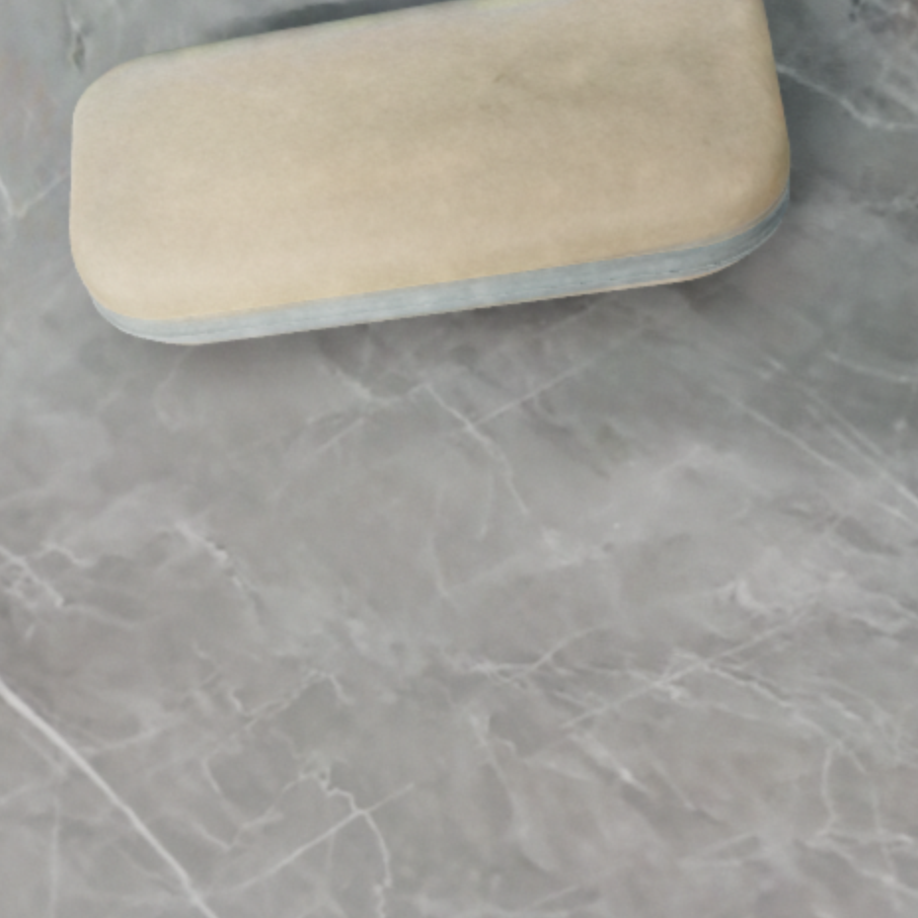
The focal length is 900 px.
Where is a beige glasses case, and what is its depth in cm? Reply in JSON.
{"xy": [184, 208], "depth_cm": 21.2}
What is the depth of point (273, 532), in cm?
24.7
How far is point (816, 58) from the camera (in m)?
0.24
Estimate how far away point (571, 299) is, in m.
0.24
